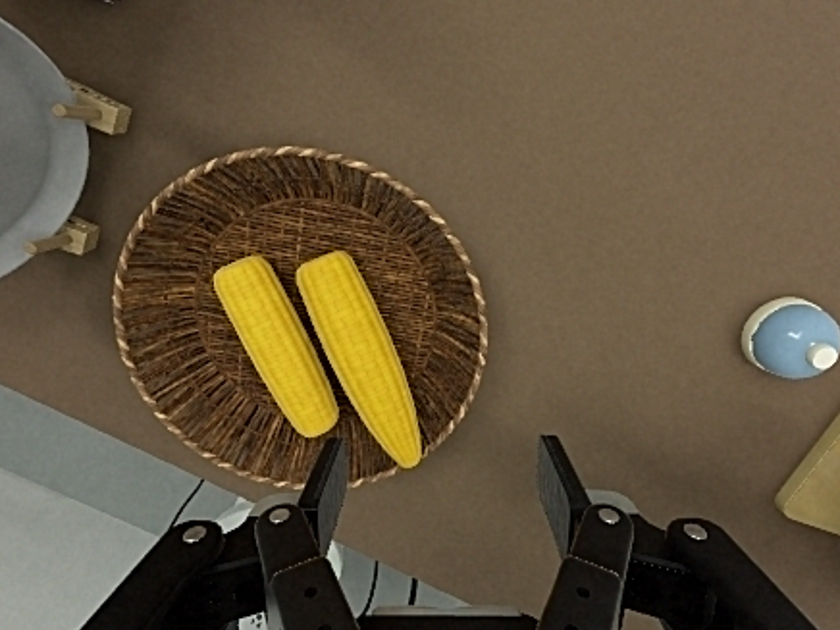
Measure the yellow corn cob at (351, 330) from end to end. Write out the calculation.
Real size ≈ 17.5 cm
Edge pixels: (318, 258), (413, 465)
Size in pixels = sqrt((413 - 318)^2 + (465 - 258)^2) = 228 px
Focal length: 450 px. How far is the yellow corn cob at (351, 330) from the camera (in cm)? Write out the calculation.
Depth = focal length * real size / size in pixels = 450 * 17.5 / 228 = 34.5 cm
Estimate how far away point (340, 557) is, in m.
0.59
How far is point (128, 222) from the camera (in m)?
0.36
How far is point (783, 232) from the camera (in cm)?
36.0
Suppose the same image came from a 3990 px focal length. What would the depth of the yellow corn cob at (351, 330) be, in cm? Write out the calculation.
Depth = focal length * real size / size in pixels = 3990 * 17.5 / 228 = 306.2 cm
